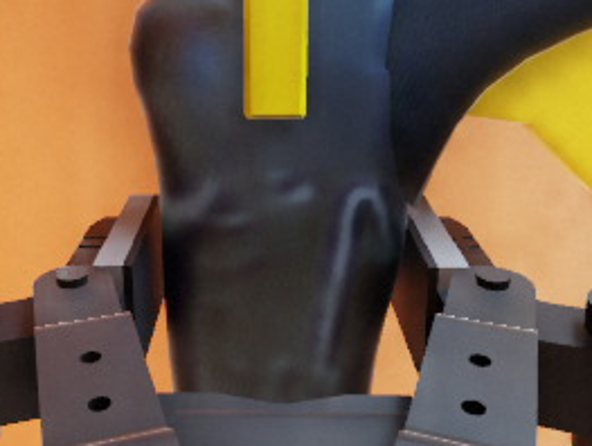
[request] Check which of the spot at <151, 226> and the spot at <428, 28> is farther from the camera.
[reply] the spot at <151, 226>
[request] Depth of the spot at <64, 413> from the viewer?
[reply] 0.077 m
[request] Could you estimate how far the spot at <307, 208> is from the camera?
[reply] 0.127 m
